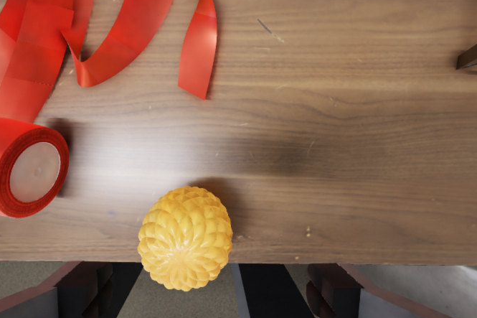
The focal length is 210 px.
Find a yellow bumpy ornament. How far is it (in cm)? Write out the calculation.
Pixel: (181, 218)
Opposite edges: (155, 280), (216, 197)
Size in pixels = sqrt((216 - 155)^2 + (280 - 197)^2) = 103 px
True size ≈ 8.9 cm
Distance from the camera = focal length * true size / size in pixels = 210 * 8.9 / 103 = 18.1 cm
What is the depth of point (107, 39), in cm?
20.6
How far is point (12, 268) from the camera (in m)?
1.171
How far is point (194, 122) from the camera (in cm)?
24.8
